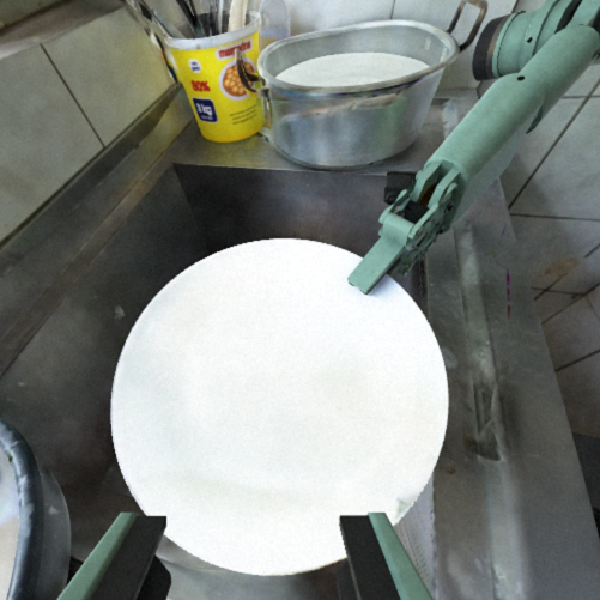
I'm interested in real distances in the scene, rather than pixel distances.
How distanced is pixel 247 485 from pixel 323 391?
90 millimetres

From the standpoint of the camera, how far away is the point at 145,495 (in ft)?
0.544

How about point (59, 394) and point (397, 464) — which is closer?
point (397, 464)

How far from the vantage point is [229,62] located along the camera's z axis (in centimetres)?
50.6

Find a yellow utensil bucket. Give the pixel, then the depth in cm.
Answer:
(204, 88), 52.9 cm

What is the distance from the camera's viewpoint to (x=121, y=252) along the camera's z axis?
0.460 m

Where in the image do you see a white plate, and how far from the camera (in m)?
(243, 338), 0.248 m

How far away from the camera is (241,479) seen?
18.3 centimetres

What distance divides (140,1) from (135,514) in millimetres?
726

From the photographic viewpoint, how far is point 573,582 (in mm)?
200

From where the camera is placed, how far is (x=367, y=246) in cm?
65.2

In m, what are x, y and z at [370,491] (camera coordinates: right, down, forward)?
(0.044, 0.128, 0.176)

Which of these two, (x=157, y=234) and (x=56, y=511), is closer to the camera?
(x=56, y=511)

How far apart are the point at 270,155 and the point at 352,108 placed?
191mm

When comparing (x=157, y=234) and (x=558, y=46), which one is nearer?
(x=558, y=46)

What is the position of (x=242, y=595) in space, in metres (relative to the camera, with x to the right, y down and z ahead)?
(-0.059, 0.289, 0.238)

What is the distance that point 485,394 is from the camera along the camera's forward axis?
0.929 feet

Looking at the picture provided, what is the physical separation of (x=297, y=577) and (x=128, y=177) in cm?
71.4

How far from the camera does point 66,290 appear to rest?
1.218 ft
